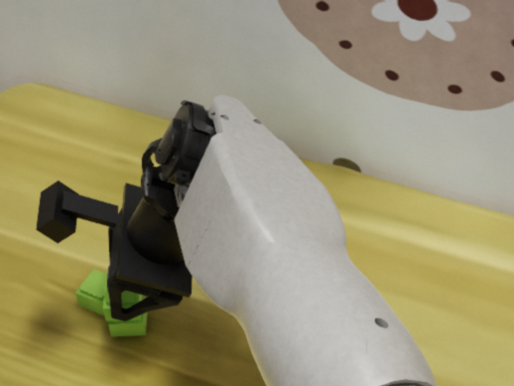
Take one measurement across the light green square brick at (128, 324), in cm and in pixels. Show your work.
Real size ≈ 3.4 cm
Edges: (109, 326), (146, 323)
Apparent size = √((146 − 109)² + (326 − 323)²) = 37 px
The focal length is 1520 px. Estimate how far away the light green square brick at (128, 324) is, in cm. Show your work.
Depth = focal length × real size ÷ apparent size = 1520 × 3.4 ÷ 37 = 139.7 cm
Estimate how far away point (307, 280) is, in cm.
105.1
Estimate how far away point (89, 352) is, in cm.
138.5
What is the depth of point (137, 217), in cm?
127.8
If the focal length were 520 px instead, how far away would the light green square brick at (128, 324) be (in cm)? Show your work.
Depth = focal length × real size ÷ apparent size = 520 × 3.4 ÷ 37 = 47.8 cm
